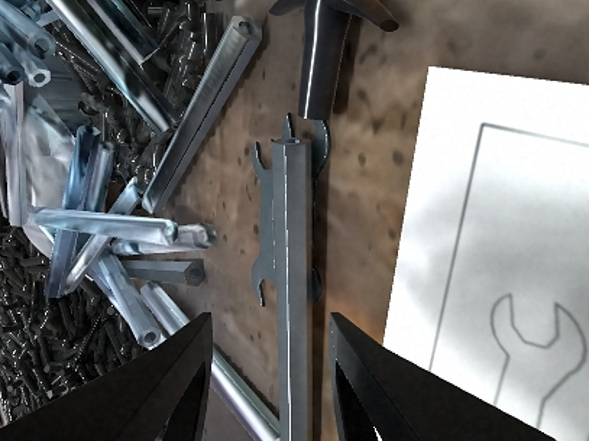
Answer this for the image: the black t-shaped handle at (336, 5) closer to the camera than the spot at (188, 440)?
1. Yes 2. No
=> 2
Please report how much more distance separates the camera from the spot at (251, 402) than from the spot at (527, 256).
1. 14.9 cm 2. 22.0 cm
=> 1
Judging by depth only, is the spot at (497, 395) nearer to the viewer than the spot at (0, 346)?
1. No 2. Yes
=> 2
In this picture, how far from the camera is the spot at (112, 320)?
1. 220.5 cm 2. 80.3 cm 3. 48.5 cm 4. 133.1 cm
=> 3
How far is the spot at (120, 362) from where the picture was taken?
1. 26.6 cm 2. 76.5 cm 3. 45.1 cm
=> 3
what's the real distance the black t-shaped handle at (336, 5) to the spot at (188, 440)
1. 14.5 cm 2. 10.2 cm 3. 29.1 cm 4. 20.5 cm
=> 1
